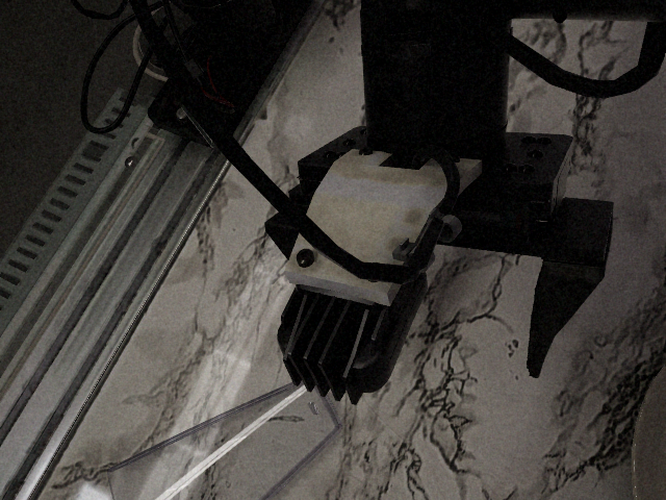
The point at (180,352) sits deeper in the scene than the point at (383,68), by 17.4 cm.
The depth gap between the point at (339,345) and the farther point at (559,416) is 16.3 cm.
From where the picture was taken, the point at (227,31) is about 41.6 cm away.
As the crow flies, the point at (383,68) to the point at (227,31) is 25.4 cm.
